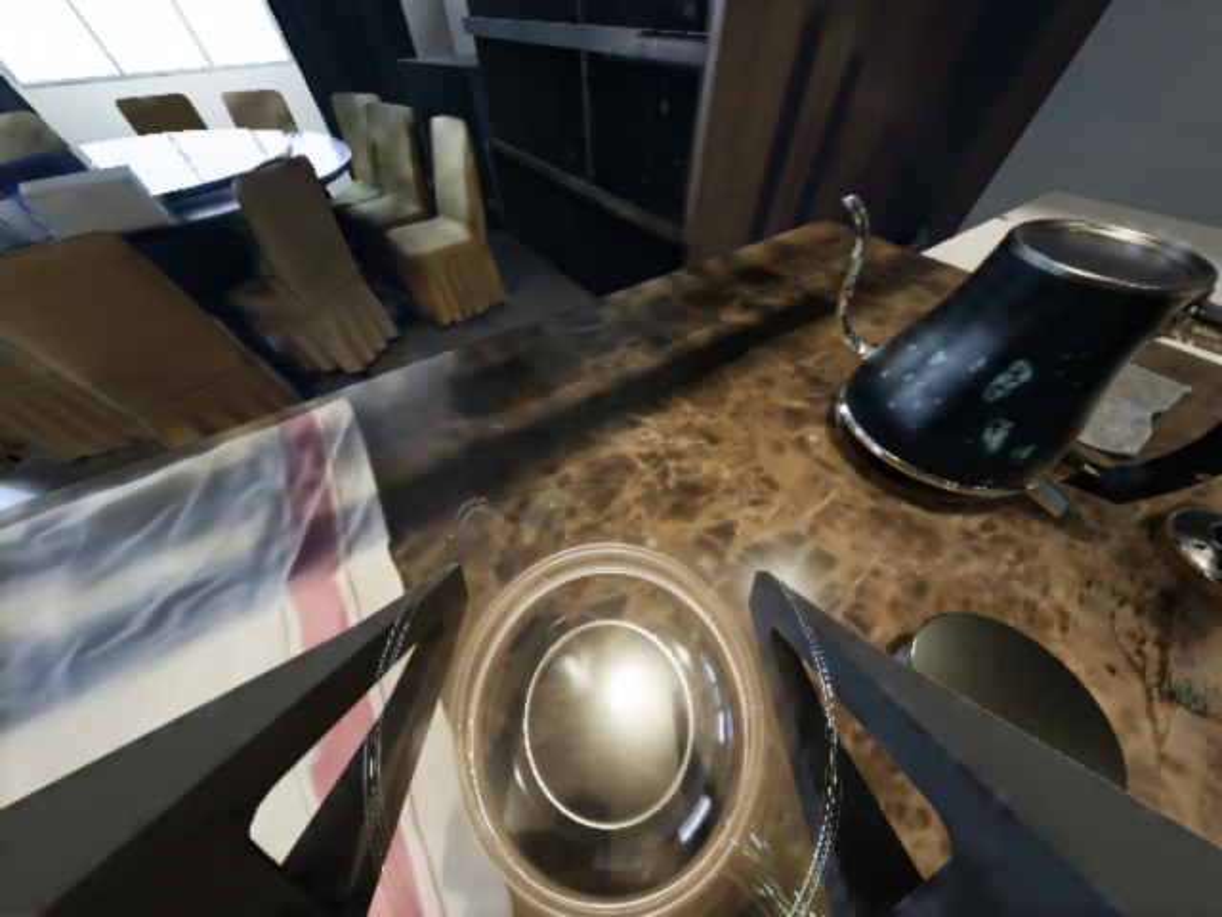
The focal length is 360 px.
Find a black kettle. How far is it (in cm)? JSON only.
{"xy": [915, 417], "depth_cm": 26.8}
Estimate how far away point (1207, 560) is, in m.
0.250
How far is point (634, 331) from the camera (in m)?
0.458
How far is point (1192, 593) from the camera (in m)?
0.254
